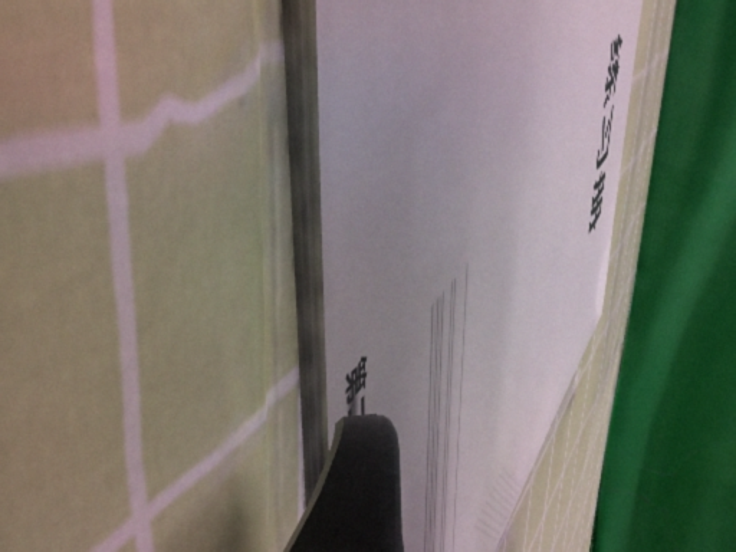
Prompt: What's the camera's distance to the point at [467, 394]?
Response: 211 millimeters

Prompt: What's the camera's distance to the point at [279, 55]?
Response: 110 millimeters

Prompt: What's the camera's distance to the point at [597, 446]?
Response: 573 millimeters

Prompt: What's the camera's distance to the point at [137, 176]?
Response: 89 millimeters

